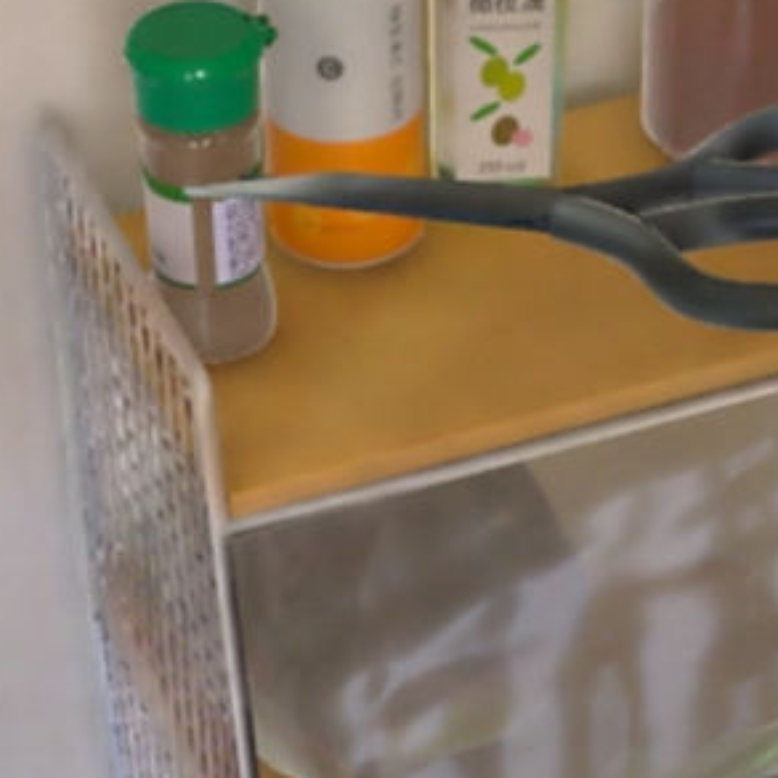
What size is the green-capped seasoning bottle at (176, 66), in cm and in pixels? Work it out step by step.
True size ~ 3.8 cm
Endpoints: (130, 66), (260, 66)
Size in the image = 260 - 130 = 130 px
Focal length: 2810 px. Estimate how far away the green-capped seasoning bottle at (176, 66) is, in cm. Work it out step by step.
Depth = focal length * true size / size in the image = 2810 * 3.8 / 130 = 82.1 cm
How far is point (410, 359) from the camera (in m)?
0.870
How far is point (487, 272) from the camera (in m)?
0.907
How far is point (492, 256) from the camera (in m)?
0.915
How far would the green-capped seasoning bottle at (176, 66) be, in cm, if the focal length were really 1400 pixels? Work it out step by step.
Depth = focal length * true size / size in the image = 1400 * 3.8 / 130 = 40.9 cm
